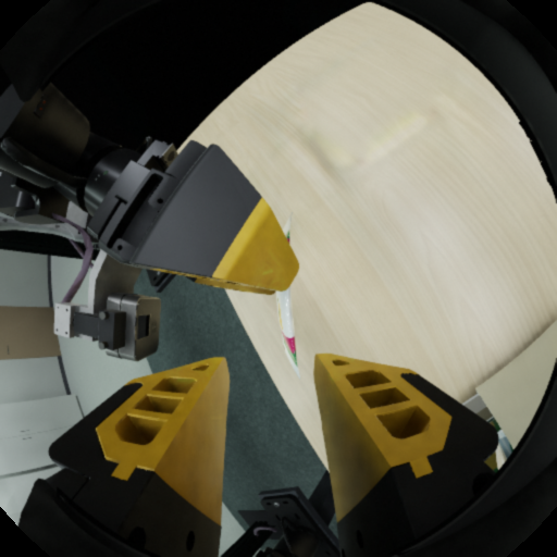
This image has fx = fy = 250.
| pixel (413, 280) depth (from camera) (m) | 0.24 |
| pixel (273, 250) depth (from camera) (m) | 0.10 |
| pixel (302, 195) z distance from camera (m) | 0.31 |
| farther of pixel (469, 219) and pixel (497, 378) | pixel (469, 219) |
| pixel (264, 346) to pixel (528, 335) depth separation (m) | 0.16 |
